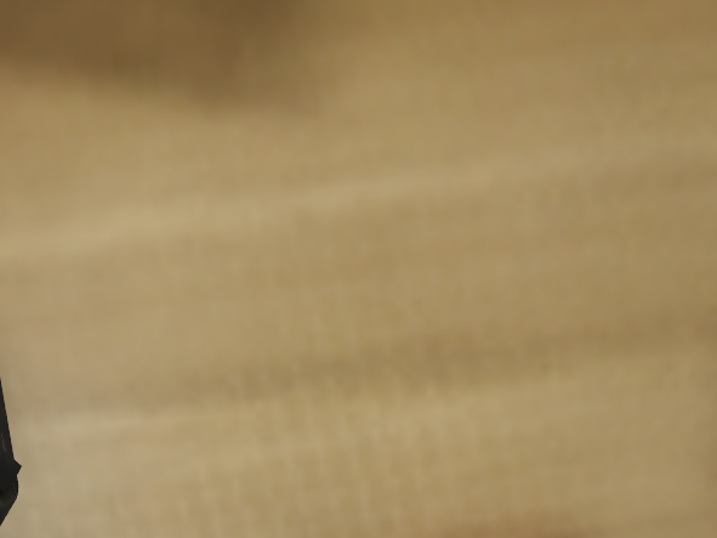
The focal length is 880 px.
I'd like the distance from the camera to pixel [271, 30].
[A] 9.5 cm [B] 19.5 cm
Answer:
A
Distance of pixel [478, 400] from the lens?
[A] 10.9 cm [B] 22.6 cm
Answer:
A
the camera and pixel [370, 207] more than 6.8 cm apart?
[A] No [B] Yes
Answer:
B
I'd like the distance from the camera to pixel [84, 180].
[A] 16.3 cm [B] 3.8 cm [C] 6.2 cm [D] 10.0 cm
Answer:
D
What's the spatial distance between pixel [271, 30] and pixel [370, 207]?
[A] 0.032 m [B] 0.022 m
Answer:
B
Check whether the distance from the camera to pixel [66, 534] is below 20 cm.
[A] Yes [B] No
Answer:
A
